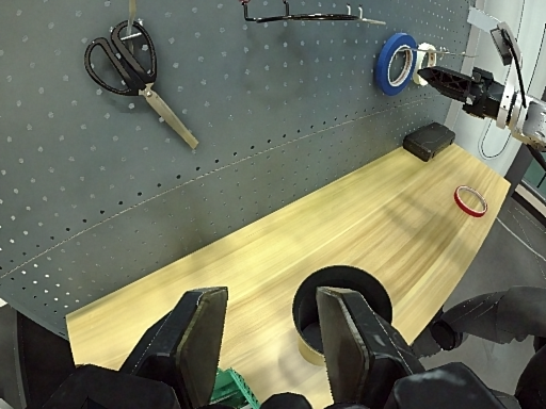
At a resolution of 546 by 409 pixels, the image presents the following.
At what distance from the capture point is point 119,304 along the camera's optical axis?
0.302m

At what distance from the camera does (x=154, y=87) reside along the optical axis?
0.199 m

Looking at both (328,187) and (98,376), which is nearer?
(98,376)

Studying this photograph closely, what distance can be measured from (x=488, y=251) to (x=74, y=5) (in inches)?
64.64

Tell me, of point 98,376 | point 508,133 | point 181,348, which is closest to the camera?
point 98,376

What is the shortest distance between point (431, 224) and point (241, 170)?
344 mm

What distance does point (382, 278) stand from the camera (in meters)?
0.330

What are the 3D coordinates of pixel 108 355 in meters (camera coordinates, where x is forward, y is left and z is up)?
(0.246, 0.220, -0.202)

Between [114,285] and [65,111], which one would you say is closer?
[65,111]

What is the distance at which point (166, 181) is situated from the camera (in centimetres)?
27.1

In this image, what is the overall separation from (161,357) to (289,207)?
399 mm

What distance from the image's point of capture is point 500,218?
115.3 centimetres

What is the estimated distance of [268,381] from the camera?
0.787ft

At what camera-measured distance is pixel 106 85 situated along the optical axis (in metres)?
0.148

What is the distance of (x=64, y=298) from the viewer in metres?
0.264

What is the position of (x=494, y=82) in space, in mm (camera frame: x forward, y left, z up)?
(197, -266, 147)

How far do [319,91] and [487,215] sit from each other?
1.450 feet
